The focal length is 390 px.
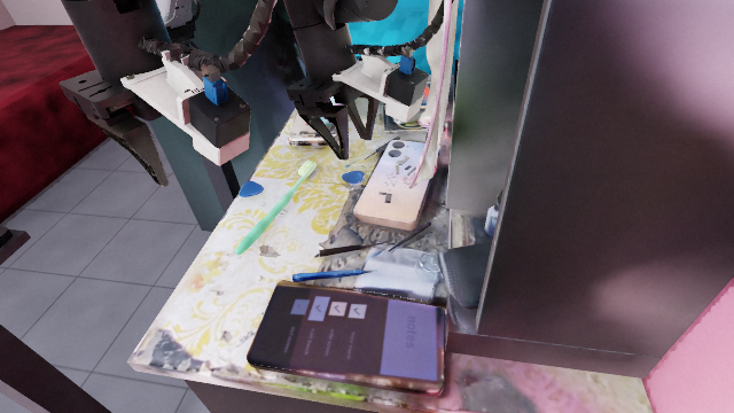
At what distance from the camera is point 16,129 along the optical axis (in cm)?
162.5

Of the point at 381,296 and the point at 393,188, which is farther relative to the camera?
the point at 393,188

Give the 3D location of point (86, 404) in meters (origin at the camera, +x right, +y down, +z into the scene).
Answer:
(-0.442, 0.312, 0.610)

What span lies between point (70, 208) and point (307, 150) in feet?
5.311

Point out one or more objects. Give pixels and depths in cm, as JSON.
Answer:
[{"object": "green toothbrush", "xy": [260, 225], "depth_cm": 44.2}, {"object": "black screwdriver", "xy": [358, 247], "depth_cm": 41.9}, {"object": "flat whitish sheet", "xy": [406, 281], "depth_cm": 38.5}, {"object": "pastel phone", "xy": [384, 213], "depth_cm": 44.4}]

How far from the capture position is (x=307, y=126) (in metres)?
0.601

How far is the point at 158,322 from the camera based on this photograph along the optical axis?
1.210 feet

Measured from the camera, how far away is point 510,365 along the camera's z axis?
31.9 centimetres

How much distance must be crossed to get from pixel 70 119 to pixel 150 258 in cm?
98.1

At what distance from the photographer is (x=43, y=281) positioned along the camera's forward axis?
1.367 m

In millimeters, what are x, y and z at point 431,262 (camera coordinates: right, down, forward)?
(66, 57, 395)

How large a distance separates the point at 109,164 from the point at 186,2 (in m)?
1.602

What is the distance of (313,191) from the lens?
19.92 inches

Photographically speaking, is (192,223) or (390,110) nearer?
(390,110)

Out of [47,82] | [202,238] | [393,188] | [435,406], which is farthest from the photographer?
[47,82]

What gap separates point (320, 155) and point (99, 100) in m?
0.324

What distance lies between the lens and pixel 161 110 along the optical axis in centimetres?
27.3

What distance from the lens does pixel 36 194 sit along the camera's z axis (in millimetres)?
1734
